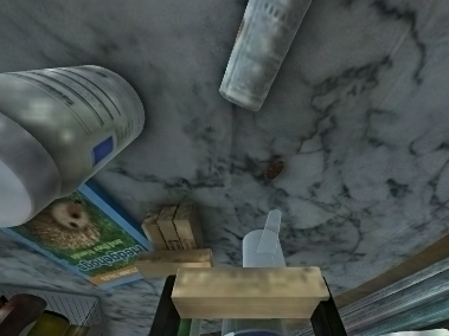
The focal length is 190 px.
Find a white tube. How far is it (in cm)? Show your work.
Location: (255, 50)
Endpoints: (244, 13), (293, 37)
Size in pixels = √((293 - 244)² + (37 - 13)²) = 55 px
Real size ≈ 2.7 cm
Depth = focal length × real size / size in pixels = 190 × 2.7 / 55 = 9.3 cm
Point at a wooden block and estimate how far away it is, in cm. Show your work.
Location: (293, 284)
Endpoints: (171, 292), (329, 292)
Size in pixels = 329 - 171 = 158 px
Real size ≈ 7.5 cm
Depth = focal length × real size / size in pixels = 190 × 7.5 / 158 = 9.0 cm
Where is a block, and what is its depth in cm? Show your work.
Location: (168, 234)
Endpoints: (166, 203), (171, 250)
Size in pixels = √((171 - 166)² + (250 - 203)²) = 47 px
Real size ≈ 4.9 cm
Depth = focal length × real size / size in pixels = 190 × 4.9 / 47 = 19.8 cm
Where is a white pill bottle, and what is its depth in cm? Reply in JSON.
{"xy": [100, 117], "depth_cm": 9.3}
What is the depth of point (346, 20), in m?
0.111
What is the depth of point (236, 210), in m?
0.198
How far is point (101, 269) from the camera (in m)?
0.246
